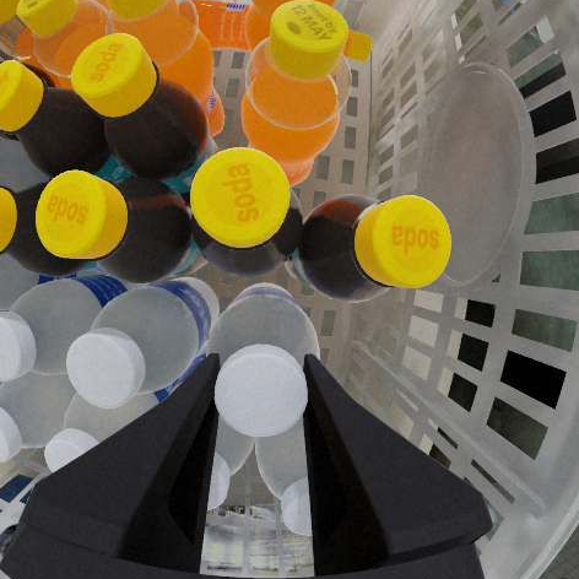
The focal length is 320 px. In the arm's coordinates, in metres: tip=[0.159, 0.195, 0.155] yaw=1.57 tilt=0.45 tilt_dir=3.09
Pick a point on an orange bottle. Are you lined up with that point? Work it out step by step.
Orange bottle: pixel (296, 115)
Spot straight below the gripper: (259, 306)
Gap right in the image: about 0.014 m
Gap up in the image: about 0.097 m
Image right, in the arm's axes = (cos(yaw), sin(yaw)) = (cos(1.57), sin(1.57)) = (0.001, 1.000)
Image up, in the arm's axes = (-sin(yaw), cos(yaw)) = (-1.000, 0.001)
Move = gap right * image right + gap up * image up = 0.014 * (0.001, 1.000) + 0.097 * (-1.000, 0.001) = (-0.097, 0.014) m
Target = tip + move = (0.159, 0.195) + (-0.097, 0.014) = (0.062, 0.209) m
Length of the move = sqrt((-0.097)^2 + 0.014^2) = 0.098 m
Lined up (within 0.02 m)? 0.098 >= 0.02, so no
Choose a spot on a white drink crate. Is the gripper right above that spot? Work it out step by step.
White drink crate: pixel (469, 188)
Spot straight below the gripper: (259, 306)
Gap right in the image: about 0.093 m
Gap up in the image: about 0.071 m
Image right, in the arm's axes = (cos(yaw), sin(yaw)) = (cos(1.57), sin(1.57)) = (0.001, 1.000)
Image up, in the arm's axes = (-sin(yaw), cos(yaw)) = (-1.000, 0.001)
Move = gap right * image right + gap up * image up = 0.093 * (0.001, 1.000) + 0.071 * (-1.000, 0.001) = (-0.071, 0.093) m
Target = tip + move = (0.159, 0.195) + (-0.071, 0.093) = (0.088, 0.288) m
Length of the move = sqrt((-0.071)^2 + 0.093^2) = 0.117 m
Lined up (within 0.02 m)? 0.117 >= 0.02, so no
